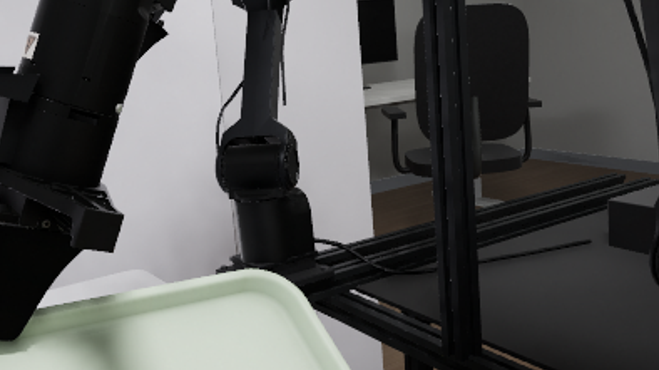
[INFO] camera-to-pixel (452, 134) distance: 0.73 m
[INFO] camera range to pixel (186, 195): 1.33 m
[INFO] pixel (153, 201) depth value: 1.29 m
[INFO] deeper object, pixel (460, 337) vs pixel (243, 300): pixel (460, 337)
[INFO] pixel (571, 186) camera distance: 1.38 m
